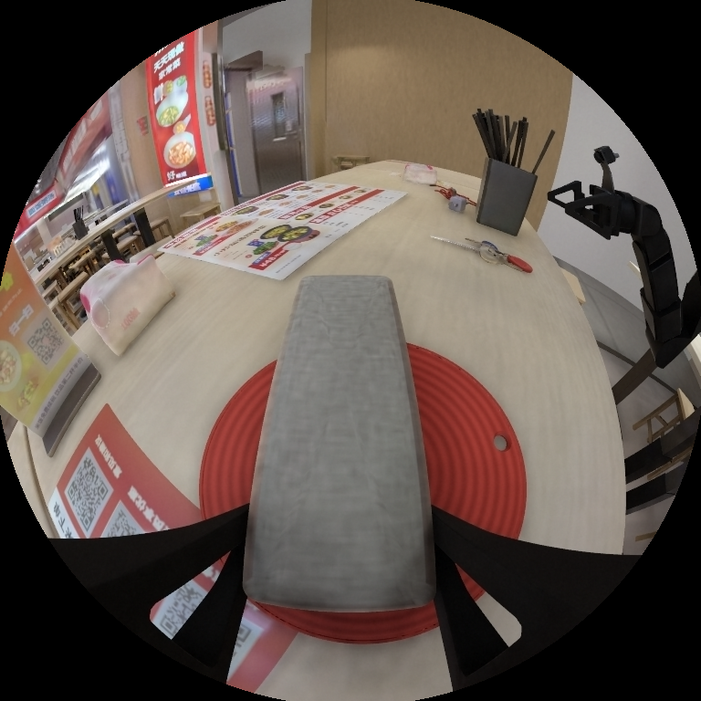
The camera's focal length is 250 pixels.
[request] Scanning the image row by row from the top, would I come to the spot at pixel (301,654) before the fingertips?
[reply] no
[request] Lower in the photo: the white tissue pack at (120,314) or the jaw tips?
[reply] the jaw tips
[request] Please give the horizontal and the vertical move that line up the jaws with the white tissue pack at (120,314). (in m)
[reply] left: 0.197, up: 0.088
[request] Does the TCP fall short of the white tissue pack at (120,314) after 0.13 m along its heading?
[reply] no
